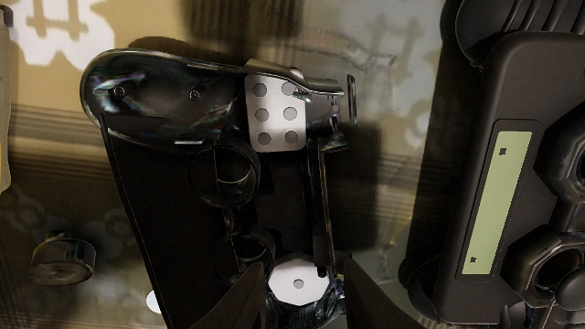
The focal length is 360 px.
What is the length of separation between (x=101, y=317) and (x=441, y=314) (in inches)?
7.31

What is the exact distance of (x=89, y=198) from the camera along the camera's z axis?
175mm

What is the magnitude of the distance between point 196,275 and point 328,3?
0.424ft

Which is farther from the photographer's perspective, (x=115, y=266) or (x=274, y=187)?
(x=115, y=266)

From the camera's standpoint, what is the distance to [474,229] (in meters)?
0.132

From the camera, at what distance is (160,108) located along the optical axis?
0.134m

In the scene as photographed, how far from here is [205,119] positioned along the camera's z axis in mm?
143

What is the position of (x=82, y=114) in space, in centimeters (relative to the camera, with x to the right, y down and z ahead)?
(-9.2, -2.2, 15.7)

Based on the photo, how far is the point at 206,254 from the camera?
0.541ft

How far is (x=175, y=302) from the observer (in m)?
0.159

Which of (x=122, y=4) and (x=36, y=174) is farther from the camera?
(x=36, y=174)

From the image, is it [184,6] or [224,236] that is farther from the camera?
[224,236]

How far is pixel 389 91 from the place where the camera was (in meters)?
0.151

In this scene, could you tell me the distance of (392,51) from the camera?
0.144 metres

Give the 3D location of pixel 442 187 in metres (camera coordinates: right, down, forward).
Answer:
(0.071, 0.011, 0.170)

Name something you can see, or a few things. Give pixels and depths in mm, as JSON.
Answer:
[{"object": "grey rumble motor", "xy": [74, 269], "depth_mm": 172}]

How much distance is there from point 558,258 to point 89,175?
19.9cm

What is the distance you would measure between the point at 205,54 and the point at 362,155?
0.265 ft
